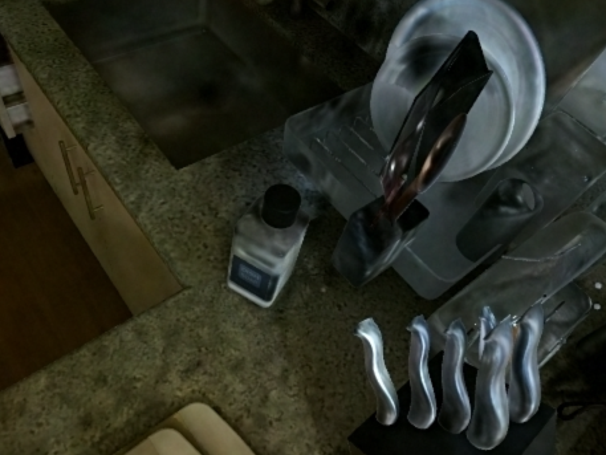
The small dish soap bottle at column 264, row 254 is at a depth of 54.3 centimeters.
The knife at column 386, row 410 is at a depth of 40.3 centimeters.
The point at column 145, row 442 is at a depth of 49.0 centimeters.
